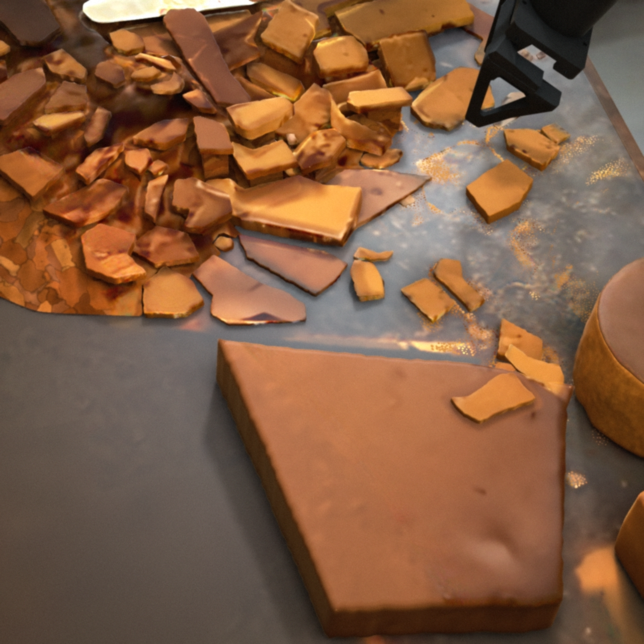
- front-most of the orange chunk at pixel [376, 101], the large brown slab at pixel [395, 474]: The large brown slab
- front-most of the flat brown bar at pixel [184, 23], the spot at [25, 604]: The spot at [25, 604]
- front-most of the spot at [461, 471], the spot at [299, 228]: The spot at [461, 471]
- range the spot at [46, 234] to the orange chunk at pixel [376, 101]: 28.9cm
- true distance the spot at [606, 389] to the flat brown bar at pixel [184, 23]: 46.8cm
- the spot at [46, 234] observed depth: 100.8cm
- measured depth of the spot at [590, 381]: 91.9cm
